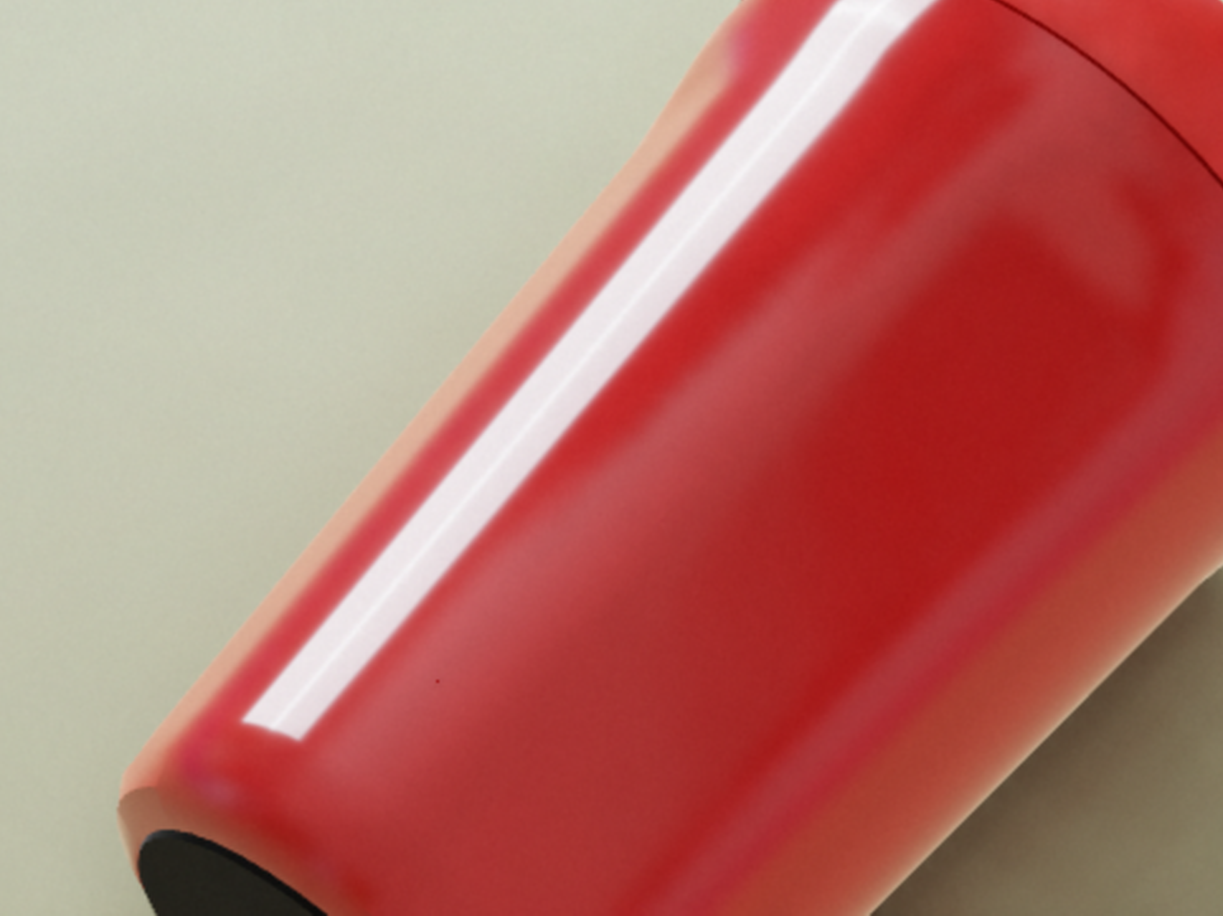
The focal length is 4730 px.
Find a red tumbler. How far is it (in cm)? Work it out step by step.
Pixel: (625, 678)
Opposite edges: (462, 359), (997, 787)
Size in pixels = sqrt((997 - 462)^2 + (787 - 359)^2) = 685 px
Physical size: about 7.3 cm
Depth = focal length * physical size / size in pixels = 4730 * 7.3 / 685 = 50.4 cm
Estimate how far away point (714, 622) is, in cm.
48.0
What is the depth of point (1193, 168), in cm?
50.8
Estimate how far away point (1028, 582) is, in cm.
49.6
